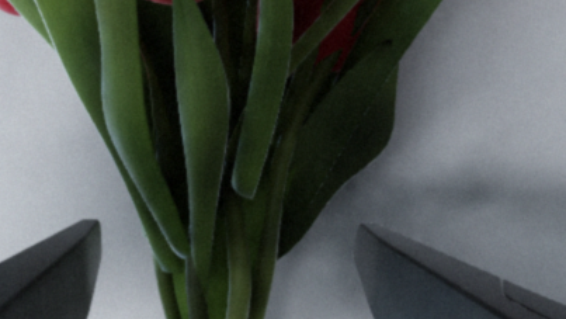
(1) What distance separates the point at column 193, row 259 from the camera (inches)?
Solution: The point at column 193, row 259 sits about 4.2 in away.
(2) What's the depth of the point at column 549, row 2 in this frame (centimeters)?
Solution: It's about 12.2 cm away.
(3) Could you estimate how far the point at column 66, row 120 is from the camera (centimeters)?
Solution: About 16.9 cm.
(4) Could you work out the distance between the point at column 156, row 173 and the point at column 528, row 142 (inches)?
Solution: approx 3.7 in
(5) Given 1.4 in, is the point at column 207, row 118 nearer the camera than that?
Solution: no
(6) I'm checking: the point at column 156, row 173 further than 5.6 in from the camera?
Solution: no
